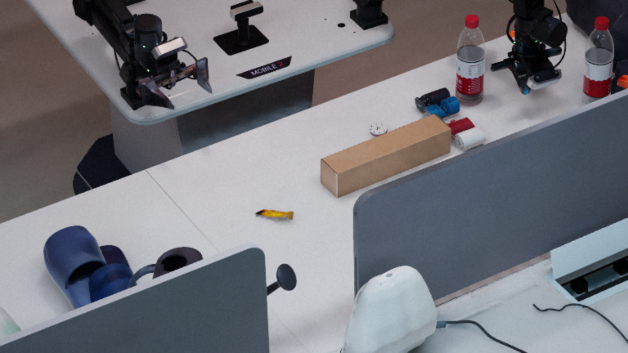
The 3D distance between the water bottle at (598, 57) and point (588, 251) comes to 54 cm.
Along the camera's viewing axis, the brown rectangular box at (410, 145) is 428 cm out.
From where the picture was taken, the water bottle at (598, 57) is about 438 cm away.
Measured point to point, the brown rectangular box at (410, 145) and point (385, 149) are 5 cm apart.
Along the camera's viewing axis, point (405, 196) is 374 cm out.
Point (513, 16) is at a depth of 437 cm.
Measured from the camera, point (440, 227) is 384 cm away.
The picture puts point (385, 149) at a depth of 427 cm.
